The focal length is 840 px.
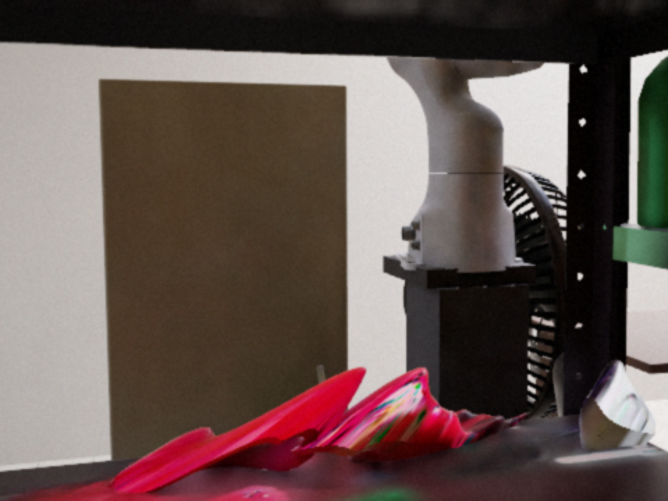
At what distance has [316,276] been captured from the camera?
57.68 inches

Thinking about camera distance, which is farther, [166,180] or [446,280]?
[166,180]

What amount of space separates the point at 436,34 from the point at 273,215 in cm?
71.2

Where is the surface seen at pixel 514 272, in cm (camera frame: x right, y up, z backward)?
(26.2, -3.1, -120.7)

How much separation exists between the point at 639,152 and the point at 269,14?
371 millimetres

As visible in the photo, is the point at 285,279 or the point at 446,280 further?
the point at 285,279

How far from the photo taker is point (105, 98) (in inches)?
53.15

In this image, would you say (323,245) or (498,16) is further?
(323,245)

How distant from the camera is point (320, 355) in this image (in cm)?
148.0

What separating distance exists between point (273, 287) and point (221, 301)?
90mm

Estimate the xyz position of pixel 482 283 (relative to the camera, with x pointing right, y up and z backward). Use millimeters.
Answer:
(213, -47, -1195)

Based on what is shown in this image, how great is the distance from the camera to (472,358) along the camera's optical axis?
46.92 inches

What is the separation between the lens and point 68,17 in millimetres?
689

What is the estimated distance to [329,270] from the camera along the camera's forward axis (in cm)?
147.0

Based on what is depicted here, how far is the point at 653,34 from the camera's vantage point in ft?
2.363

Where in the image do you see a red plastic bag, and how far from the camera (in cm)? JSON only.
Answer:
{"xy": [267, 447], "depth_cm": 70.1}

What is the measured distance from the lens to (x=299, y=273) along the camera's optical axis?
4.780 ft

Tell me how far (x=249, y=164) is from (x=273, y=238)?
0.131 m
